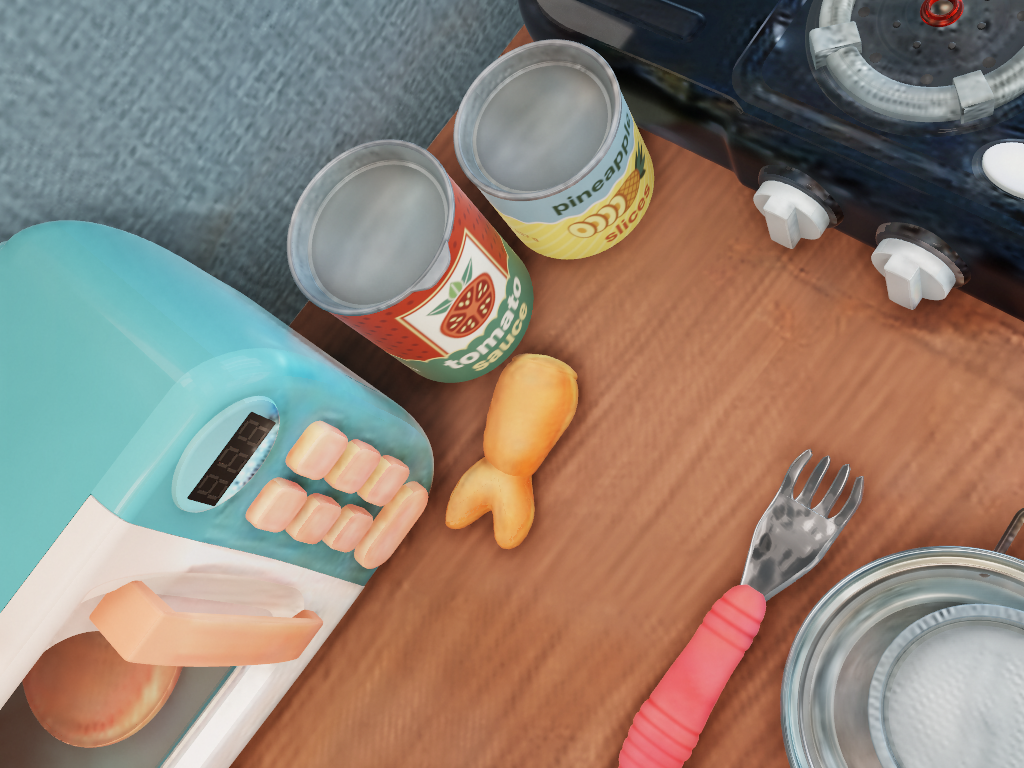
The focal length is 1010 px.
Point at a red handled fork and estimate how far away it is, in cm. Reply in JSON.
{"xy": [778, 534], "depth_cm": 35.1}
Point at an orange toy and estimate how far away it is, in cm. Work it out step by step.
Location: (529, 406)
Edge pixels: (490, 510), (550, 357)
Apparent span = √((550 − 490)² + (510 − 357)²) = 164 px
True span ≈ 6.3 cm
Depth = focal length × true span / apparent span = 1010 × 6.3 / 164 = 38.8 cm
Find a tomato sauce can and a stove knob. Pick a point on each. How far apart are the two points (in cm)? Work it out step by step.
Tomato sauce can: pixel (369, 231), depth ≈ 36.3 cm
Stove knob: pixel (790, 221), depth ≈ 36.1 cm
Offset in the image plane ≈ 15.1 cm
Depth offset = 36.3 − 36.1 = 0.2 cm
Total distance = √(offset in the image plane² + depth offset²) = √(15.1² + 0.2²) = 15.1 cm
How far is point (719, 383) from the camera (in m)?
0.38
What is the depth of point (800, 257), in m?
0.38
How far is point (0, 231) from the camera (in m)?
0.34
